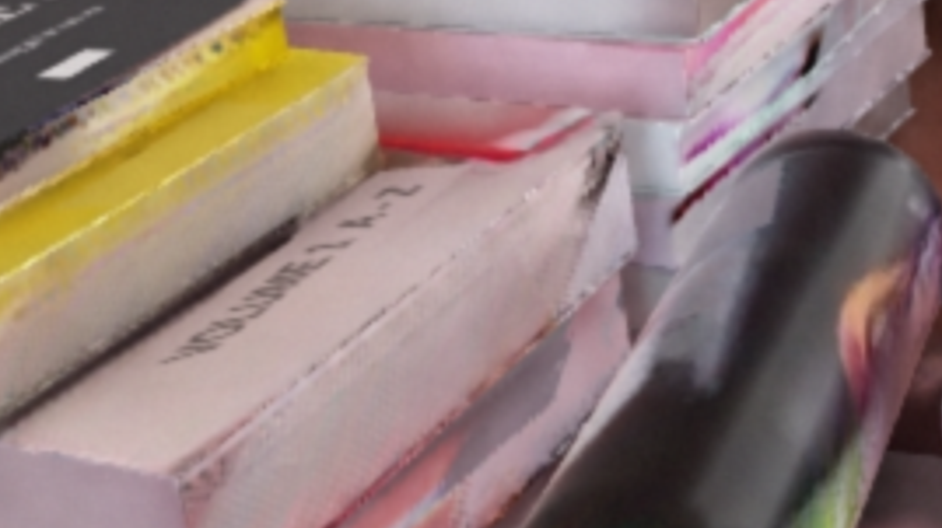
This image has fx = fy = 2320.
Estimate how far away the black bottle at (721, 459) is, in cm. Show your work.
Physical size: about 6.9 cm
Endpoints: (602, 398), (854, 527)
Size in pixels = sqrt((854 - 602)^2 + (527 - 398)^2) = 283 px
Depth = focal length * physical size / size in pixels = 2320 * 6.9 / 283 = 56.6 cm
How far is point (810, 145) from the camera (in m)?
0.683
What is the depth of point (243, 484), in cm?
53.3
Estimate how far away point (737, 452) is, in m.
0.535
